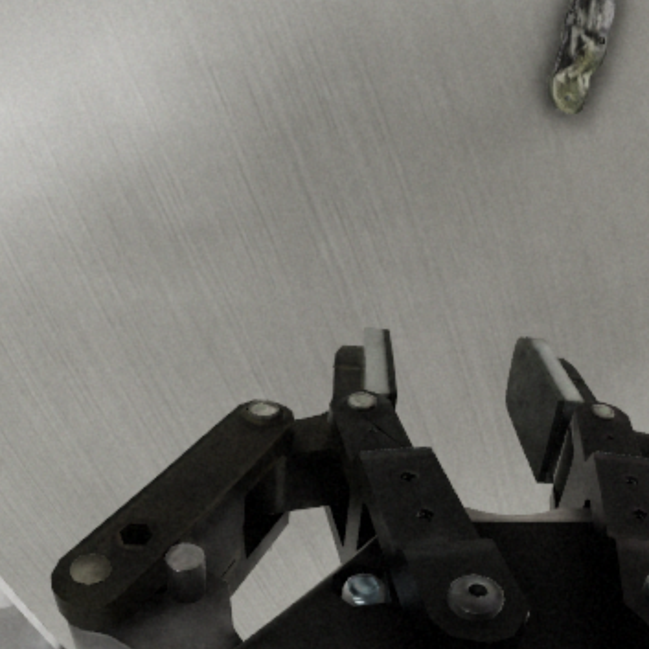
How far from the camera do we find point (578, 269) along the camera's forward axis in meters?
0.311

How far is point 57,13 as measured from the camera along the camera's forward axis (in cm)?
24.7

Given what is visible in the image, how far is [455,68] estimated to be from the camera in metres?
0.269

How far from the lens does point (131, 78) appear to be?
10.33 inches

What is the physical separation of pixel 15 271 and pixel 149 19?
0.459 ft

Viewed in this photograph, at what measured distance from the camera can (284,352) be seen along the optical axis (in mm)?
320

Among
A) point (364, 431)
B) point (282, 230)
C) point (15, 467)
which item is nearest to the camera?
point (364, 431)

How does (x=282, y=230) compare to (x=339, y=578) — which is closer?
(x=339, y=578)

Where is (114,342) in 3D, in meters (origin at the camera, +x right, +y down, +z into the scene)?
(-0.106, 0.010, 0.313)

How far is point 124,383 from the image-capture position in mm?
322

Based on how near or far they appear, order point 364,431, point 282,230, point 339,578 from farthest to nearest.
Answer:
point 282,230, point 364,431, point 339,578

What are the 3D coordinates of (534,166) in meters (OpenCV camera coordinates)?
(0.100, -0.075, 0.288)

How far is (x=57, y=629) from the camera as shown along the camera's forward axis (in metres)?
0.400

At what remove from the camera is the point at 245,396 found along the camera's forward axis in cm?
32.9

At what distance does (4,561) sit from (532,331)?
36.1 centimetres

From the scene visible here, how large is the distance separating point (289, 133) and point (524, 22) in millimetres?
121

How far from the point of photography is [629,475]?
0.094m

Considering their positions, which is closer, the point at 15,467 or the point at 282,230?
the point at 282,230

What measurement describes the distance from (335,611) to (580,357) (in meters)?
0.292

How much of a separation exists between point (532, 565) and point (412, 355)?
24.2 centimetres

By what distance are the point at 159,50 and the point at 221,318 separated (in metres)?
0.131

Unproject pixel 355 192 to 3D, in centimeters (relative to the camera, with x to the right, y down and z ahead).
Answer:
(1.4, -6.1, 29.0)
